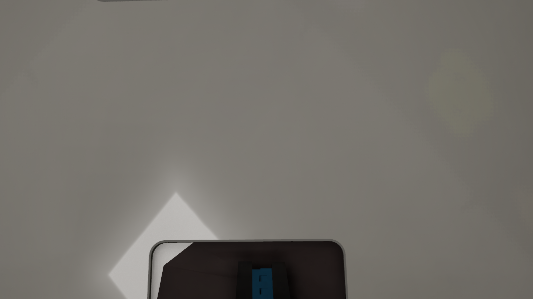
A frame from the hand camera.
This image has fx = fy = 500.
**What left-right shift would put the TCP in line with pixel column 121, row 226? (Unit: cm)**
4.1 cm to the left

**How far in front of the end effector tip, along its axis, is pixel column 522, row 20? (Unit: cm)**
7.6 cm

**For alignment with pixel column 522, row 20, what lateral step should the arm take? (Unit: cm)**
9.1 cm to the right

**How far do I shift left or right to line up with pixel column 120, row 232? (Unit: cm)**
4.1 cm to the left

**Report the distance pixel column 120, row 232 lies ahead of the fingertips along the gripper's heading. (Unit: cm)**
1.6 cm

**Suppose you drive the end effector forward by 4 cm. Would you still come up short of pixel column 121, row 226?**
no

